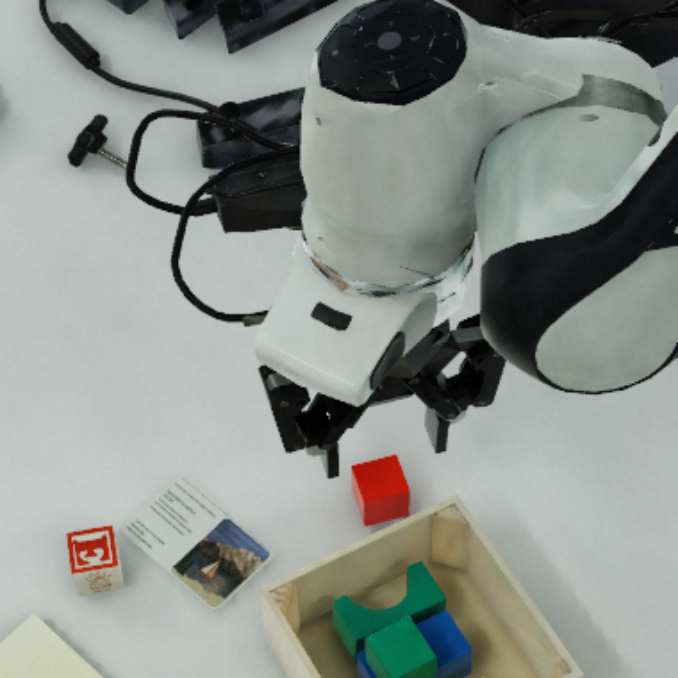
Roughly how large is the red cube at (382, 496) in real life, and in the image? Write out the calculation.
True size ≈ 4.0 cm
Endpoints: (373, 460), (388, 520)
Size in the image = √((388 - 373)² + (520 - 460)²) = 62 px
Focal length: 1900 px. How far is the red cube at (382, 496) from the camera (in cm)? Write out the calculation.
Distance = focal length × true size / size in the image = 1900 × 4.0 / 62 = 122.6 cm
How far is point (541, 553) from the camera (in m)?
1.16
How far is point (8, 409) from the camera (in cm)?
127.2
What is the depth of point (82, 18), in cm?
149.6
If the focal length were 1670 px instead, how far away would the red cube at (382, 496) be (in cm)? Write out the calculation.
Distance = focal length × true size / size in the image = 1670 × 4.0 / 62 = 107.7 cm
